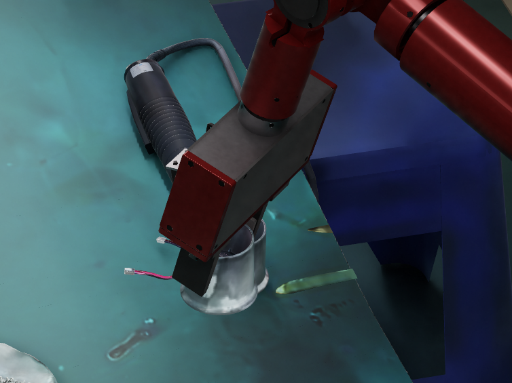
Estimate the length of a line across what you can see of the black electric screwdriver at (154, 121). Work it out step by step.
Real size ≈ 4.4 cm
Edge pixels: (137, 129), (183, 109)
Size in pixels = sqrt((183 - 137)^2 + (129 - 109)^2) = 50 px
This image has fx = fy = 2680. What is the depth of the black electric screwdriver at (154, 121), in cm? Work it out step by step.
Depth = focal length * real size / size in pixels = 2680 * 4.4 / 50 = 235.8 cm
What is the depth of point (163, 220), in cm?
195.2
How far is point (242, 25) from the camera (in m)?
2.989
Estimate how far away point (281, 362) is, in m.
2.151
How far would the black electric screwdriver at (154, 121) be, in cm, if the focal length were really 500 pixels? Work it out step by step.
Depth = focal length * real size / size in pixels = 500 * 4.4 / 50 = 44.0 cm
